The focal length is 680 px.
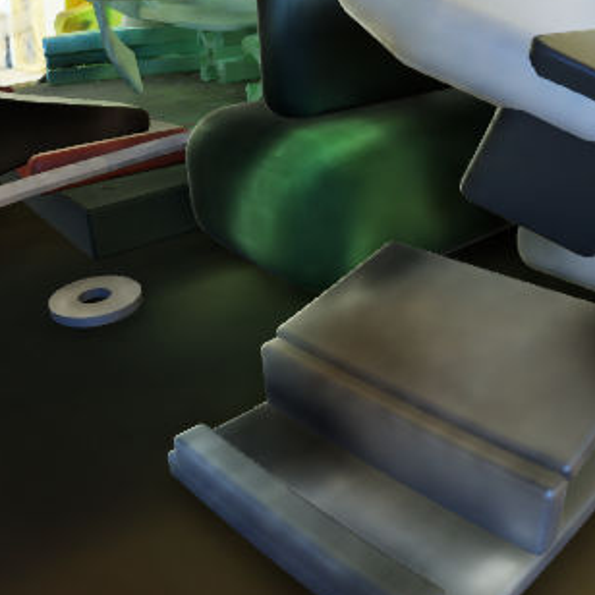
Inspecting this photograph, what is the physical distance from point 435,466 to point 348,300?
1.10 inches

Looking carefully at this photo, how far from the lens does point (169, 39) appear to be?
35.8 cm

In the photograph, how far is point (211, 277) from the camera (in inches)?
5.59

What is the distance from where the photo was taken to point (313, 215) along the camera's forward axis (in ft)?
0.399

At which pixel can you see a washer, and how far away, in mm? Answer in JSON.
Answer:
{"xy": [111, 288], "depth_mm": 133}

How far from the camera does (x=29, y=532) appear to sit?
0.250 ft

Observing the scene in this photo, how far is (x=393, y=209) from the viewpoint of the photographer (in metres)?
0.125

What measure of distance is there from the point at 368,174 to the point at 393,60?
3.3 cm

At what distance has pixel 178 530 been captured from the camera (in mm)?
77

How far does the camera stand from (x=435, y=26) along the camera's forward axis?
0.281 feet

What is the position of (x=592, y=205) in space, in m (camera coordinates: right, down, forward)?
(0.043, -0.013, 0.092)

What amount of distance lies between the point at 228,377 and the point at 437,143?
0.062 metres

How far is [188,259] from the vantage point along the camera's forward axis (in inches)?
5.96

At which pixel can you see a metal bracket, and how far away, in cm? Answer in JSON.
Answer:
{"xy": [381, 447], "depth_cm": 7.5}

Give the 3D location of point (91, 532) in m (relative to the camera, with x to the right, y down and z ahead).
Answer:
(-0.025, 0.029, 0.076)

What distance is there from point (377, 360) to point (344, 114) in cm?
7.1
